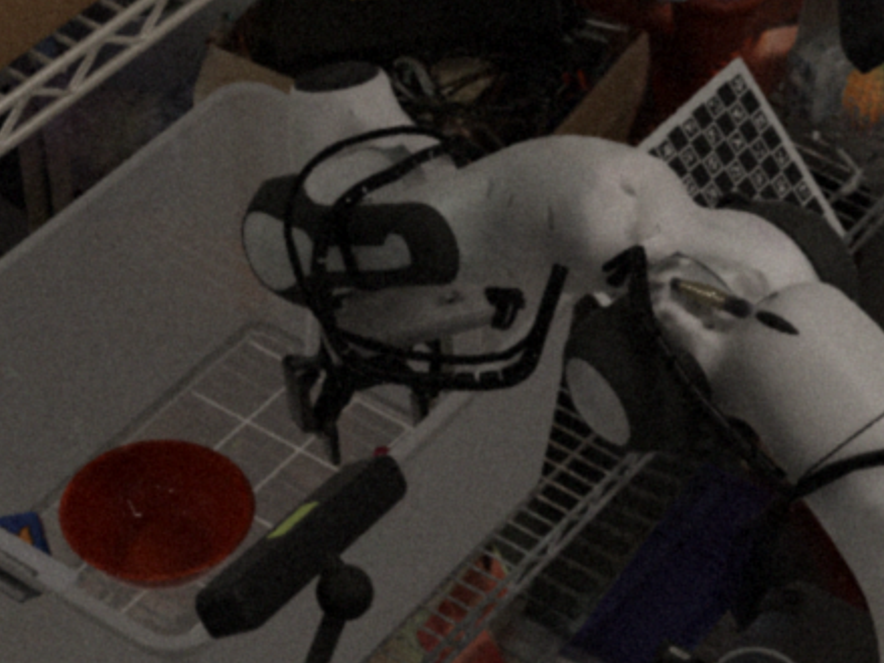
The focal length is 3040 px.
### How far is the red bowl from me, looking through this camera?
Around 2.57 m.

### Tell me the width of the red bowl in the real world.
That'd be about 0.16 m.

